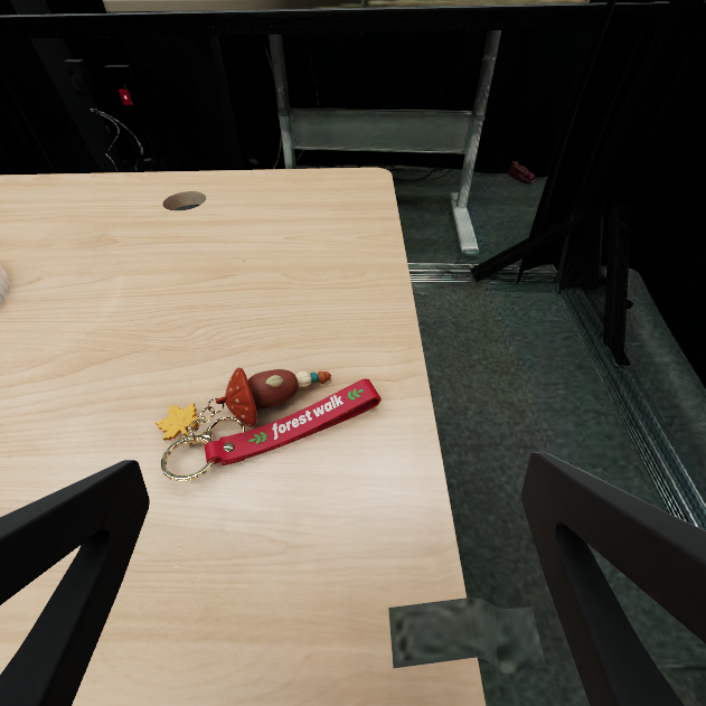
[request] Let me know the depth of pixel (x=208, y=69). Measure in m. Round it.
[reply] 1.54 metres
[request] How far is the red strap keychain at (x=359, y=396) located from pixel (x=34, y=150)? Measure in m. Round it.
[reply] 1.77 metres
[request] Pixel (x=356, y=510) — depth? Measure in m. Round it.
[reply] 0.21 metres
[request] What's the range from the camera to the red strap keychain at (x=359, y=396)? Measure in m. Round it.
[reply] 0.24 metres
